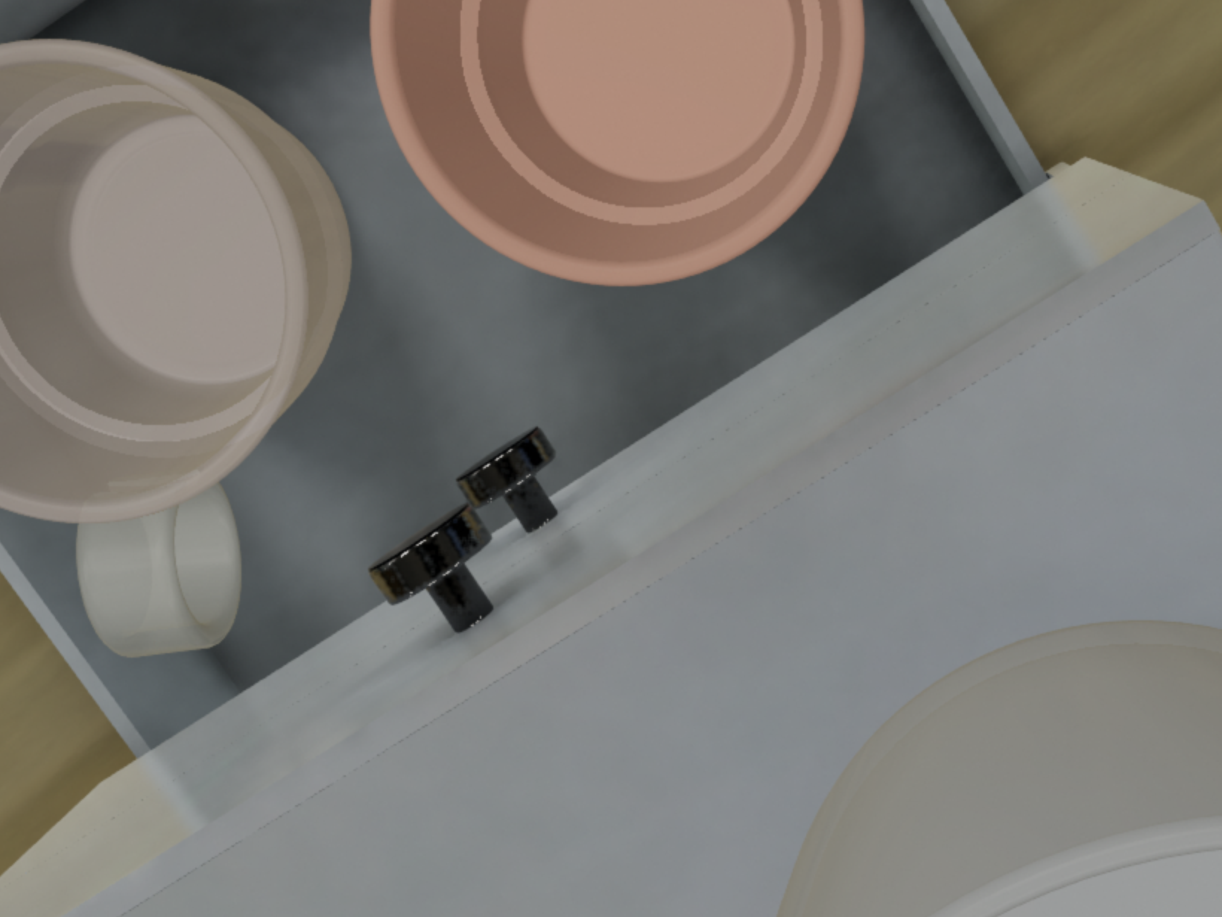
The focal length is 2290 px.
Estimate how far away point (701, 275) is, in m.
0.36
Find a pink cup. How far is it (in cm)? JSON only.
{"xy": [565, 111], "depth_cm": 35.2}
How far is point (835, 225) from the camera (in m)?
0.36
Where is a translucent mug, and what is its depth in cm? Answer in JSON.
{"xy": [167, 327], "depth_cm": 36.1}
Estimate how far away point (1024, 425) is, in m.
0.21
